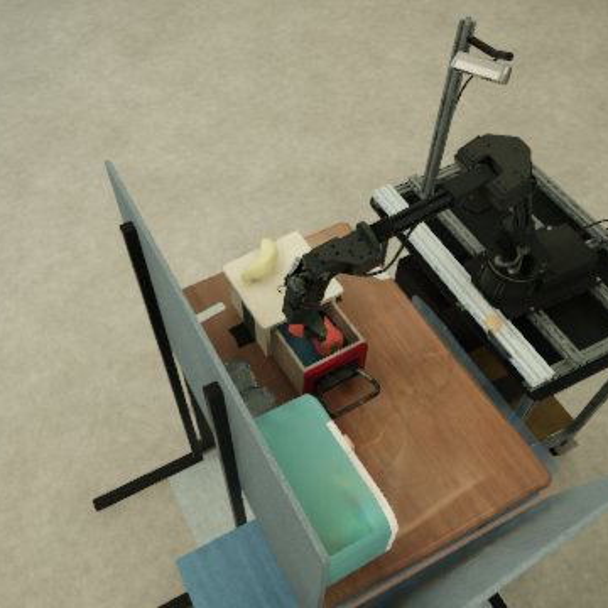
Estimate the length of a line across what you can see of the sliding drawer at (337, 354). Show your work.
Real size: about 13.6 cm
Endpoints: (291, 381), (364, 339)
Apparent size = sqrt((364 - 291)^2 + (381 - 339)^2) = 84 px
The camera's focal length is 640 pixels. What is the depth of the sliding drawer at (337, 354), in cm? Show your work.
Depth = focal length * real size / apparent size = 640 * 13.6 / 84 = 103.6 cm
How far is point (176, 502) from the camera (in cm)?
162.3
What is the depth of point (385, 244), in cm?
143.2
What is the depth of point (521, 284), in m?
1.058
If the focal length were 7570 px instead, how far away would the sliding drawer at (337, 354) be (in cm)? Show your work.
Depth = focal length * real size / apparent size = 7570 * 13.6 / 84 = 1225.6 cm
